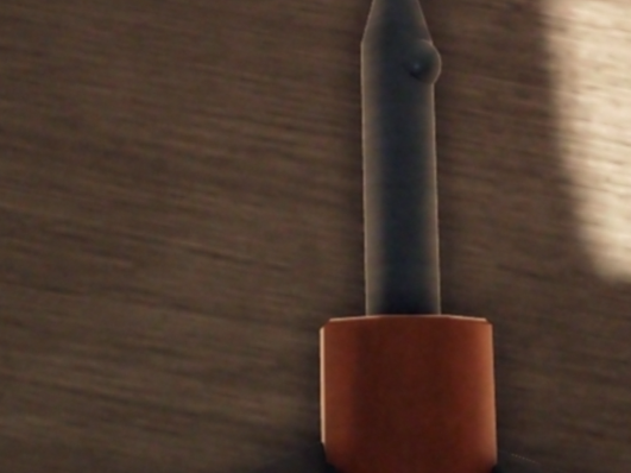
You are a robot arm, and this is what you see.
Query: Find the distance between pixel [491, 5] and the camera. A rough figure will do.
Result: 0.10m
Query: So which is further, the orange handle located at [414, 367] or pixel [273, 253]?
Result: pixel [273, 253]
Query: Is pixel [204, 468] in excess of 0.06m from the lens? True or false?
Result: true
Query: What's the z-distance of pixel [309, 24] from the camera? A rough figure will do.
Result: 0.10m
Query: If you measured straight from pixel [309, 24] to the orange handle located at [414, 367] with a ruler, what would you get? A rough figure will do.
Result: 0.04m
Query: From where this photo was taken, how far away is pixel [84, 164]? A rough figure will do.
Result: 0.10m
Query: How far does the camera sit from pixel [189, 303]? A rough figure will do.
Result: 0.10m
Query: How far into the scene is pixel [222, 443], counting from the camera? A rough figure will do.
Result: 0.10m
